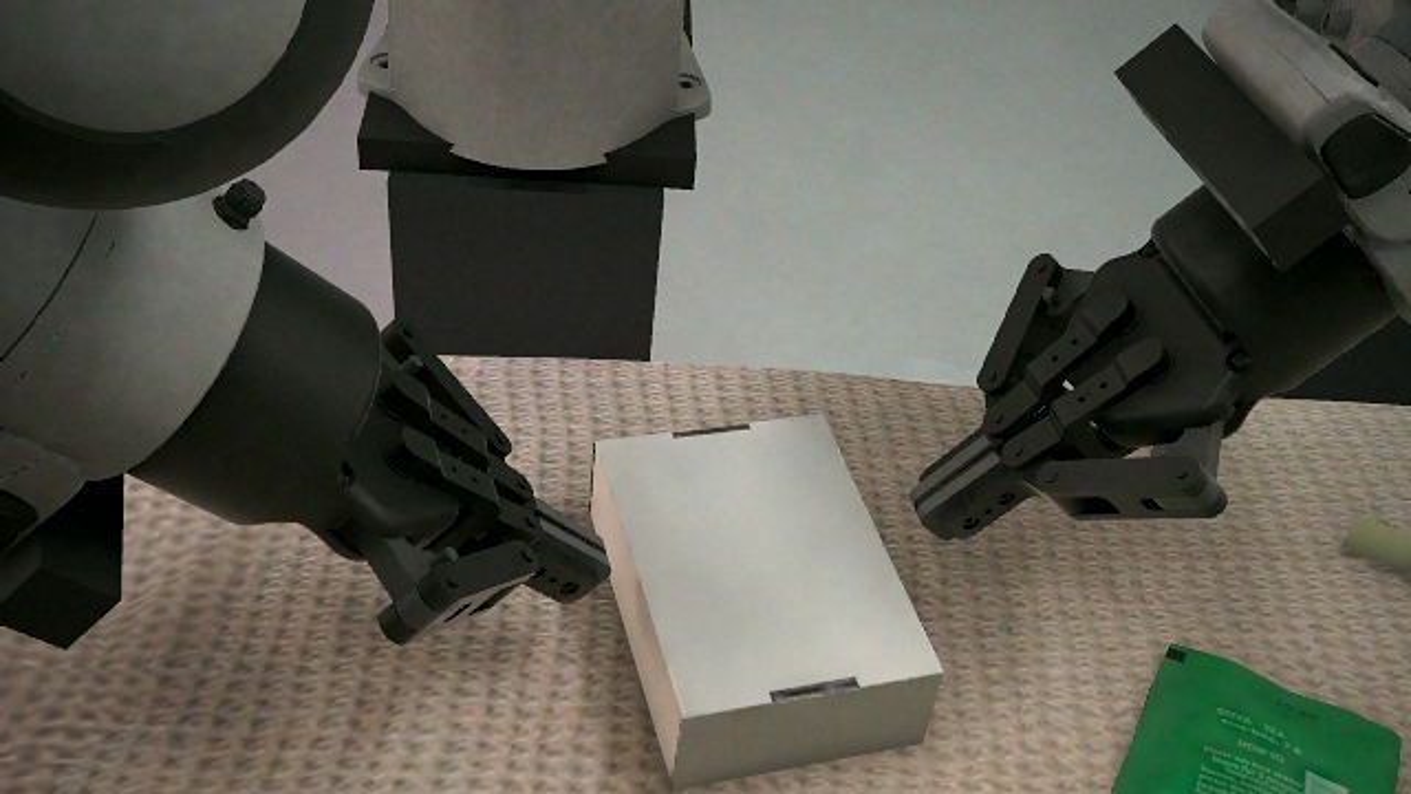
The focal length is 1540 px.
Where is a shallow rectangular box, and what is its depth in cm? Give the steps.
Pixel: (724, 532)
Endpoints: (626, 632), (888, 553)
Span in the image = sqrt((888 - 626)^2 + (632 - 553)^2) = 274 px
Real span ≈ 9.8 cm
Depth = focal length * real span / span in the image = 1540 * 9.8 / 274 = 55.1 cm
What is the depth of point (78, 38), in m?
0.256
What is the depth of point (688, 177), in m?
0.789
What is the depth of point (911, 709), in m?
0.528
